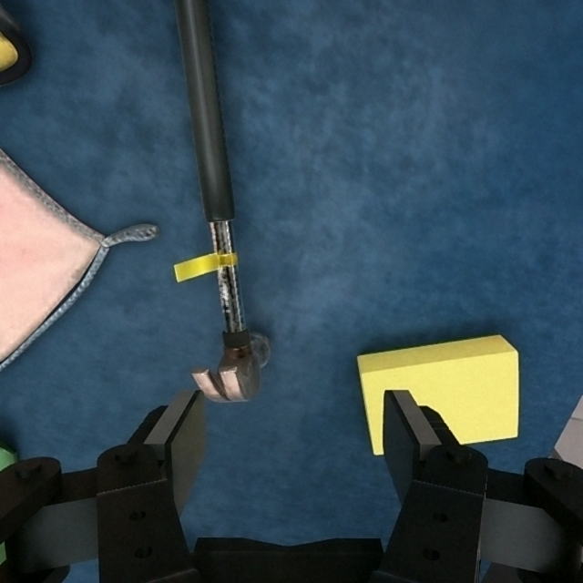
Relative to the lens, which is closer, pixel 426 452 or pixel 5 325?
pixel 426 452

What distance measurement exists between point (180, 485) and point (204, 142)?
0.185 metres

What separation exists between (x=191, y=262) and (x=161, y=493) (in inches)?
7.28

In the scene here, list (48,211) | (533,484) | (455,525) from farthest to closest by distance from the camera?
(48,211) → (533,484) → (455,525)

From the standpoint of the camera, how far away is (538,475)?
97 mm

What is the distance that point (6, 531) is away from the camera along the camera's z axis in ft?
0.285

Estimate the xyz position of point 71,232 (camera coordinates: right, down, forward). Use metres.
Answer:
(-0.138, -0.037, 0.307)

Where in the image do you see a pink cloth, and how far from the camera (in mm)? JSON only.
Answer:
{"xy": [63, 250], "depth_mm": 308}

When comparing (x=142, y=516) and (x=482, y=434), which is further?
(x=482, y=434)

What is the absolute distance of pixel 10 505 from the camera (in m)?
0.089

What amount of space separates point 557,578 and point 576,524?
20 mm

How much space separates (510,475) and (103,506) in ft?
0.273

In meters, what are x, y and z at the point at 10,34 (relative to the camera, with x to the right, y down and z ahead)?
(-0.146, -0.133, 0.253)

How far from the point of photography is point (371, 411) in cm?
32.6

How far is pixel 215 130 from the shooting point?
0.257 metres

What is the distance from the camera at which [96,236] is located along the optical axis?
30.7 cm

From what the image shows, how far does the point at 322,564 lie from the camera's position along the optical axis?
2.97 inches

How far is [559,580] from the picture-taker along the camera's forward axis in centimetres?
9.6
